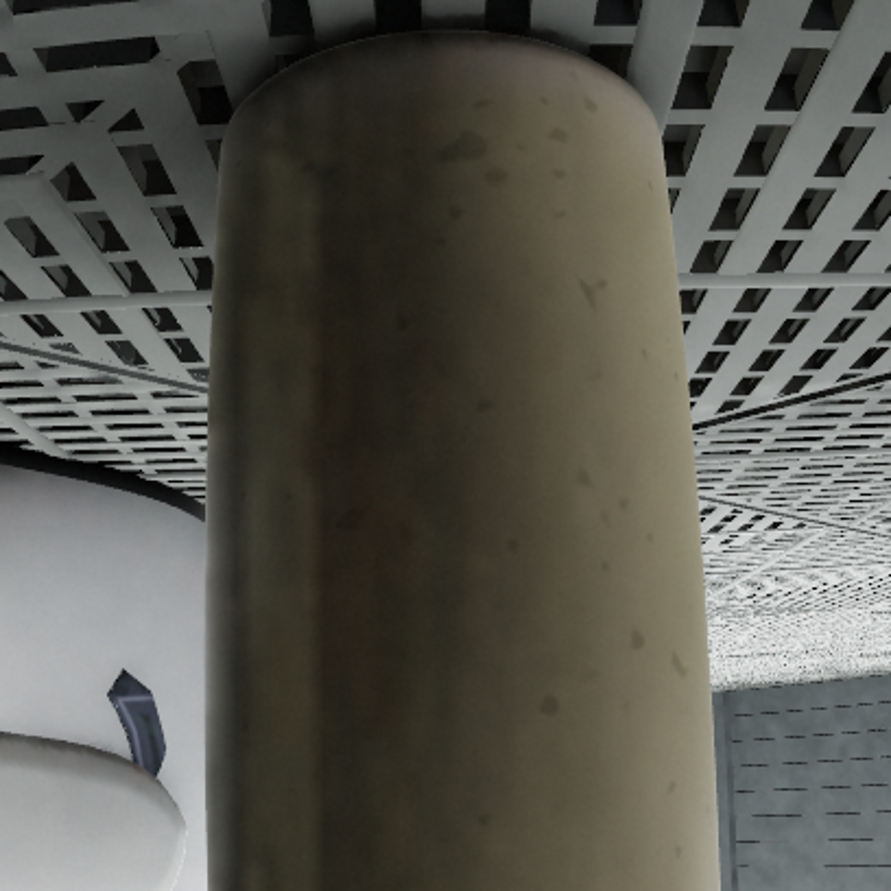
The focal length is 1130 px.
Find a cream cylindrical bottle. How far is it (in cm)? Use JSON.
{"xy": [492, 885], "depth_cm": 10.1}
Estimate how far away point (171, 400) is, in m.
0.272
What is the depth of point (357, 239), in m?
0.120
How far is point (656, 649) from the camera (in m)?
0.115
